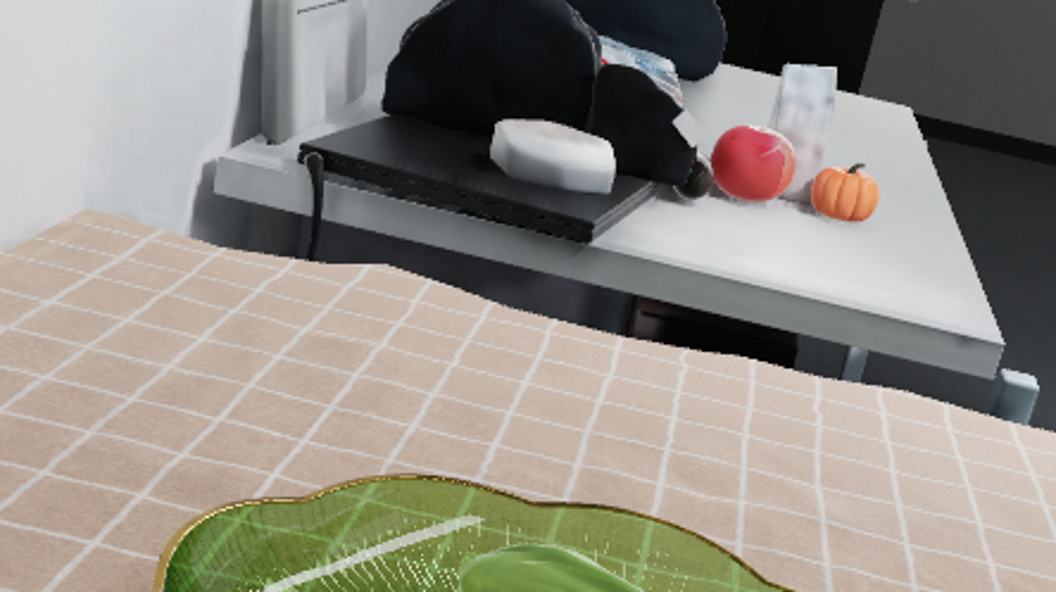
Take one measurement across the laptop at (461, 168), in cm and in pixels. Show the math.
True size ≈ 23.9 cm
Opposite edges: (330, 133), (627, 214)
Size in the image = √((627 - 330)² + (214 - 133)²) = 308 px
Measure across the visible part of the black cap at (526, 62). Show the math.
True size ≈ 23.6 cm
Opposite edges: (406, 31), (677, 102)
Size in the image = √((677 - 406)² + (102 - 31)²) = 280 px
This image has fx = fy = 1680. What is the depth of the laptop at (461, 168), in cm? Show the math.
Depth = focal length · true size / size in the image = 1680 · 23.9 / 308 = 130.4 cm
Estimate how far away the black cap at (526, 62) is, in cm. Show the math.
Depth = focal length · true size / size in the image = 1680 · 23.6 / 280 = 141.6 cm
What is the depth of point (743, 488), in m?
0.792
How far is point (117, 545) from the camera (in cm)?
60.6
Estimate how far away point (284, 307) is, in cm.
89.3
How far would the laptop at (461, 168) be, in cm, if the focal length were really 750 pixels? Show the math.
Depth = focal length · true size / size in the image = 750 · 23.9 / 308 = 58.2 cm
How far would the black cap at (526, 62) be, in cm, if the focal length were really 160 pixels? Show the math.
Depth = focal length · true size / size in the image = 160 · 23.6 / 280 = 13.5 cm
